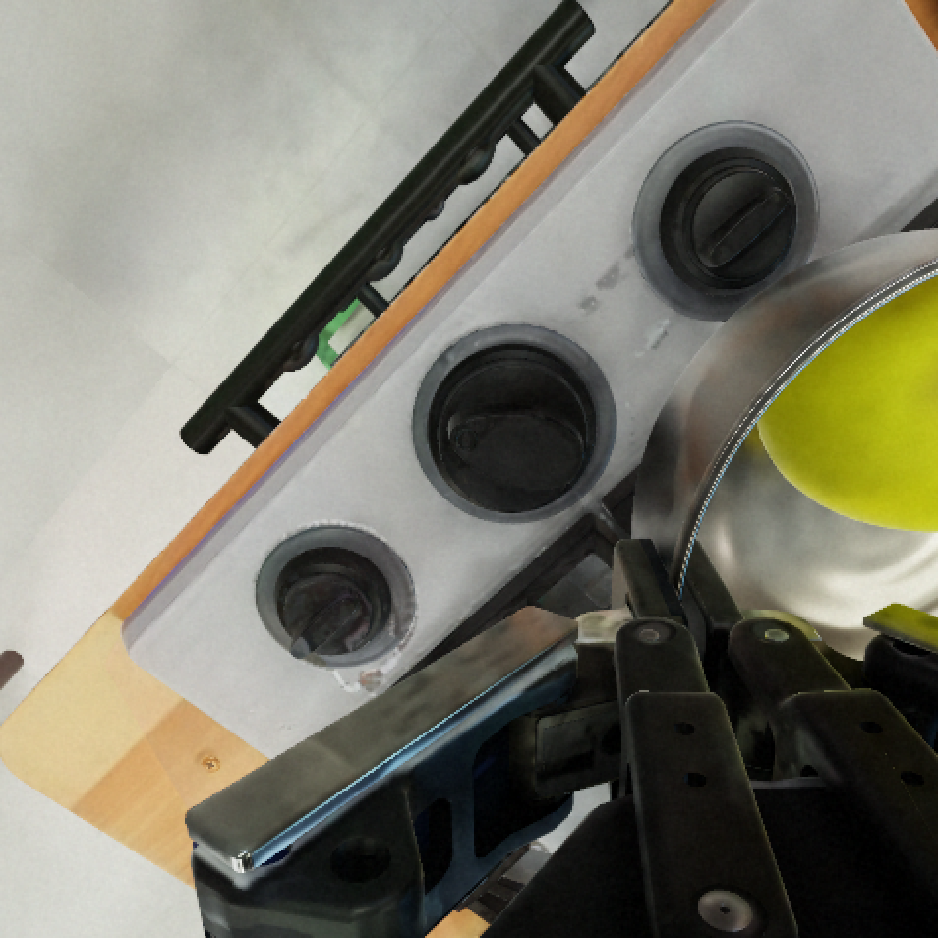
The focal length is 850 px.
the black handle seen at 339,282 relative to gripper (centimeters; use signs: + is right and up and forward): (-9, +4, +16)
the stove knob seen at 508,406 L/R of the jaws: left
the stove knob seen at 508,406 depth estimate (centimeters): 23
